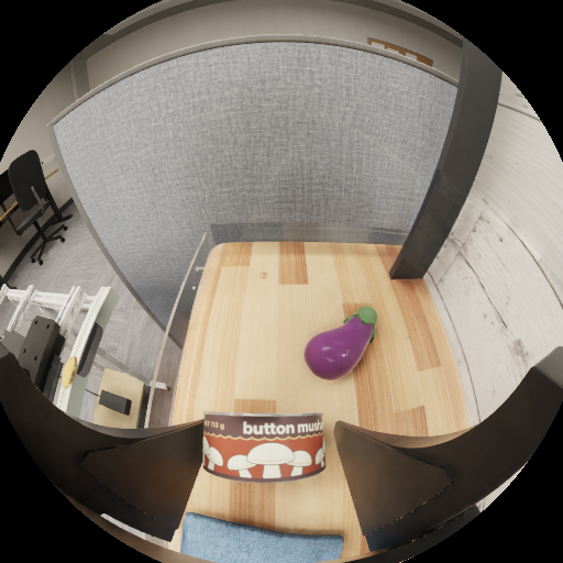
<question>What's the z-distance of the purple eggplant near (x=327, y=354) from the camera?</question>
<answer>Approximately 140 mm.</answer>
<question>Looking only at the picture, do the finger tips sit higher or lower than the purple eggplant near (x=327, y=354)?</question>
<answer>Lower.</answer>
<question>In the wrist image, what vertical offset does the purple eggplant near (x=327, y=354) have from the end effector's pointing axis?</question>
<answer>Up by 23 mm.</answer>
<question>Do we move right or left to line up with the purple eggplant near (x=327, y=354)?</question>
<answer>Right.</answer>
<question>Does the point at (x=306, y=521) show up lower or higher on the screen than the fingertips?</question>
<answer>Lower.</answer>
